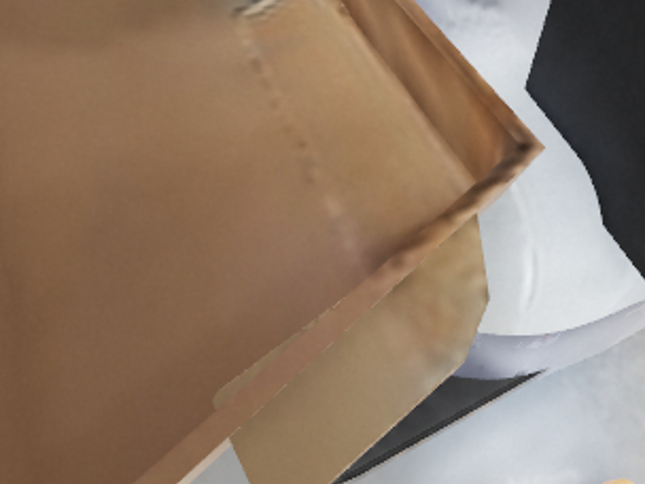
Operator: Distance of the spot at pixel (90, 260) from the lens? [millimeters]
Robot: 179 mm
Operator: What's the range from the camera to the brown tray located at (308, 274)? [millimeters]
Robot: 162 mm
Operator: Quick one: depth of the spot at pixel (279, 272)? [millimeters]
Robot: 164 mm
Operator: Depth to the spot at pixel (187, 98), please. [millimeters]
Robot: 219 mm
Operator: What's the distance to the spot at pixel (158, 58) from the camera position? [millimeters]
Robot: 237 mm
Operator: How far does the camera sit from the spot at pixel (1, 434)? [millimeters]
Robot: 141 mm
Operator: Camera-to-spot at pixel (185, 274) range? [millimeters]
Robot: 170 mm
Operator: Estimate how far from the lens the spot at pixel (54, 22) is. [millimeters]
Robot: 261 mm
